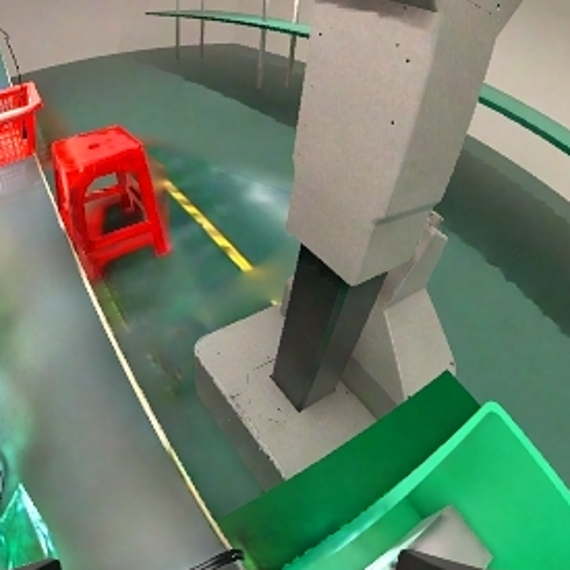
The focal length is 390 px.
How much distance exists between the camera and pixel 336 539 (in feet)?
1.059

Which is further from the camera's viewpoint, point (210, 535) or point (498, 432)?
point (498, 432)

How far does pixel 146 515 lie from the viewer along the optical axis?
8.55 inches

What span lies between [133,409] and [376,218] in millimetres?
365

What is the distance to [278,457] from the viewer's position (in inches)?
30.60

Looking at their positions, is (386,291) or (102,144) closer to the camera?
(386,291)

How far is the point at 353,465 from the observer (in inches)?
15.68

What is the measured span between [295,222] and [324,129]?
0.561 feet

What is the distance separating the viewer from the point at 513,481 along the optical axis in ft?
1.490

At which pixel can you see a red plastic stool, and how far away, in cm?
[90,164], 122.3 cm

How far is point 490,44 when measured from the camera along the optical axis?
386 mm

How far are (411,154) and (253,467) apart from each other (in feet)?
2.577

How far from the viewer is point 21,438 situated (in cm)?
23.5

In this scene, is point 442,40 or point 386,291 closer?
point 442,40

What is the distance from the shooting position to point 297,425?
2.766 ft

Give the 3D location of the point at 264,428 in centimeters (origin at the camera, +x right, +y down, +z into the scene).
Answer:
(-4.3, 31.8, 82.5)

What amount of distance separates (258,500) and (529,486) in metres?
0.397

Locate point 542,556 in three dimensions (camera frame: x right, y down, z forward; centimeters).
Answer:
(42.2, 39.0, 40.7)
